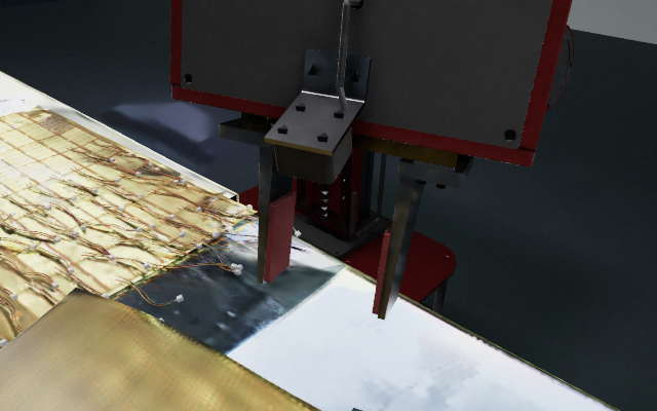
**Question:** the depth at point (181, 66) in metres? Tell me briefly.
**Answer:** Measured from the camera, point (181, 66) is 0.247 meters away.

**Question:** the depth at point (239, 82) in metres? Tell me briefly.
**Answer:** Measured from the camera, point (239, 82) is 0.239 meters away.

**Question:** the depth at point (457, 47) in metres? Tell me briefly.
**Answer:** Measured from the camera, point (457, 47) is 0.202 meters away.

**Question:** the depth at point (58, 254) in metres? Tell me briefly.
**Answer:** Measured from the camera, point (58, 254) is 0.456 meters away.

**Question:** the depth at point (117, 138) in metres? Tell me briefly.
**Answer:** Measured from the camera, point (117, 138) is 0.657 meters away.

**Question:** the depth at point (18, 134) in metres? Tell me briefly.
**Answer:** Measured from the camera, point (18, 134) is 0.656 meters away.

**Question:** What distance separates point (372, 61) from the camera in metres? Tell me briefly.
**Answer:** Measured from the camera, point (372, 61) is 0.215 meters away.

